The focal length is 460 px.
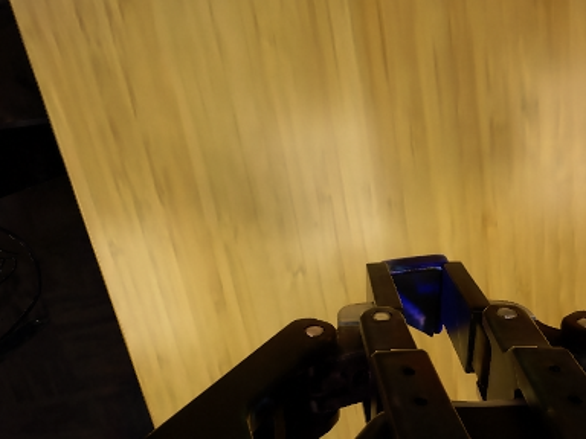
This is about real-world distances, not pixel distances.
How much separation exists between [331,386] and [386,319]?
2.2 centimetres

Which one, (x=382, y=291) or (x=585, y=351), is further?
(x=382, y=291)

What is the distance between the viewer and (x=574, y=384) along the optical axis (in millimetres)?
83

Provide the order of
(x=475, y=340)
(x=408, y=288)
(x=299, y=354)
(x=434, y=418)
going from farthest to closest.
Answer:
(x=408, y=288) > (x=475, y=340) > (x=299, y=354) > (x=434, y=418)

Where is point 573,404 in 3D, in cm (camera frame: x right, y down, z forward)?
(5.0, 3.3, 7.8)

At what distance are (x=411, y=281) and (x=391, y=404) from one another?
7.8 cm

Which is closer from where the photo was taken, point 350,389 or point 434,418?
point 434,418

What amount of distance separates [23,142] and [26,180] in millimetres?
49

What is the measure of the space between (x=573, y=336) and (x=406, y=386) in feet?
0.17

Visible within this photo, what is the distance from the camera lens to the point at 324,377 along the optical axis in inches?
4.48

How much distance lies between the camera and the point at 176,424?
87 mm

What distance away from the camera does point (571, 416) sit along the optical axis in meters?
0.07

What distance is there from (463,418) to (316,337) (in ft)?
0.13

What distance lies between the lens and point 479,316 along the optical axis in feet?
0.41

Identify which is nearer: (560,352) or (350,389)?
(560,352)

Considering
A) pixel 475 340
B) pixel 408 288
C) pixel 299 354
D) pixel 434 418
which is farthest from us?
pixel 408 288

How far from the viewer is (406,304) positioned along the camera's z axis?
6.23 inches

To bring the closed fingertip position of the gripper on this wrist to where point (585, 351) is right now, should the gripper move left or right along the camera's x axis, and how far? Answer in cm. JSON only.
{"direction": "right", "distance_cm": 2.8}

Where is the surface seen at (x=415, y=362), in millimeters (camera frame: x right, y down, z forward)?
(26, 30, 93)

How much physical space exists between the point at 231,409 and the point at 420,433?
3.6 cm

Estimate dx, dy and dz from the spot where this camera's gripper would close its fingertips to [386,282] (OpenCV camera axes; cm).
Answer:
(-1.4, -0.5, -2.0)

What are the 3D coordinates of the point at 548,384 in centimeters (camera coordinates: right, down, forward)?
(4.8, 3.1, 8.3)

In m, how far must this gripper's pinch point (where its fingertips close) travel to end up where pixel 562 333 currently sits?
0.06

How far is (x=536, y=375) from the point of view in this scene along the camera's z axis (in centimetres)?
8.6

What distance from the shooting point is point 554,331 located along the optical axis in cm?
11.7

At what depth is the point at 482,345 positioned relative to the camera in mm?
120
